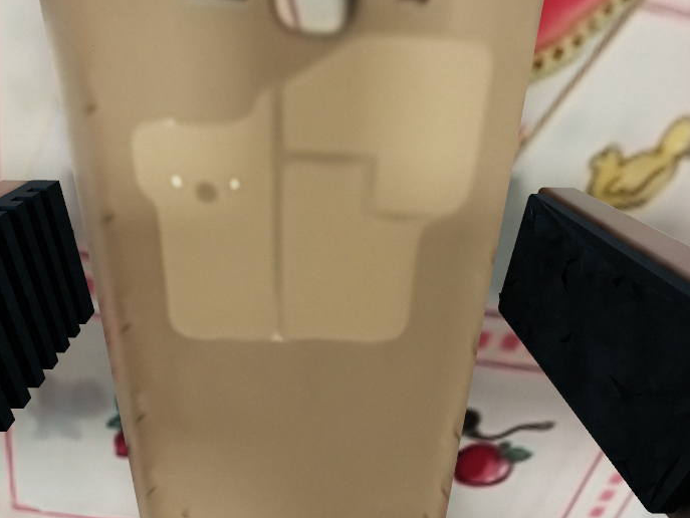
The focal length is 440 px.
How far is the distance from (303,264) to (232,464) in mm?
55

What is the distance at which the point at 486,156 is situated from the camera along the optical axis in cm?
8.2

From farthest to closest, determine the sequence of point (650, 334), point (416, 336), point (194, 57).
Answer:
point (416, 336)
point (194, 57)
point (650, 334)

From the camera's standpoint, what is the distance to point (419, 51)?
0.08m

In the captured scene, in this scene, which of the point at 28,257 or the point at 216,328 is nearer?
the point at 28,257

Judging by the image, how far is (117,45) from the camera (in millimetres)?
71

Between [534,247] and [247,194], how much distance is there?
5.0cm

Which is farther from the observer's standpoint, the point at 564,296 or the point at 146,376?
the point at 146,376

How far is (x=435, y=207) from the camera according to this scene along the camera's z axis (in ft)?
0.28

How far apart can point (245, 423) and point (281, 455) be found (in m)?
0.01

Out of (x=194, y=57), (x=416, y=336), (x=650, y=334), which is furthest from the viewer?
(x=416, y=336)

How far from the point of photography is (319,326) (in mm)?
92

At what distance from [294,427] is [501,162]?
0.234 feet

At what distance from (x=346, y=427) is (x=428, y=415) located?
20 mm

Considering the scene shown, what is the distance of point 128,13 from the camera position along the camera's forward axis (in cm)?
7.0

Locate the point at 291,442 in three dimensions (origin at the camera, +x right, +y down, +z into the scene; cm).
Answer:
(-1.3, 4.4, 10.1)

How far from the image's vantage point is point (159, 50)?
0.07 meters

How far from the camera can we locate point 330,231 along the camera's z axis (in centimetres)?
8.5

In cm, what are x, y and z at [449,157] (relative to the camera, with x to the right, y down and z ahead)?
(1.9, -1.8, 8.3)

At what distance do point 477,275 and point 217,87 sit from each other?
2.32 inches

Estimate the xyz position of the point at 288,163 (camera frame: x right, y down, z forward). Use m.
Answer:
(-0.010, -0.017, 0.080)

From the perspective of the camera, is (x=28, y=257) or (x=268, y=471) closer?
(x=28, y=257)

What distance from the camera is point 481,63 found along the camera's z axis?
78 millimetres
